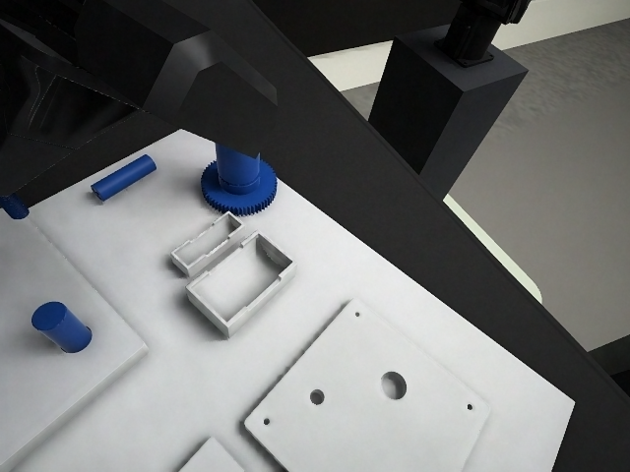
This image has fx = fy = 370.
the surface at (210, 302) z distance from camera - 25.4 centimetres
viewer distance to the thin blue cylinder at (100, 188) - 28.0 centimetres
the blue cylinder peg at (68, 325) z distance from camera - 19.4 centimetres
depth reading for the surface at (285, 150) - 36.1 centimetres
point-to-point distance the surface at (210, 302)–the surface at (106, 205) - 12.0 centimetres
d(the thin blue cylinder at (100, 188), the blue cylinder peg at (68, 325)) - 12.5 centimetres
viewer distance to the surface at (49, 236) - 26.7 centimetres
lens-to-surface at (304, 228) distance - 30.3 centimetres
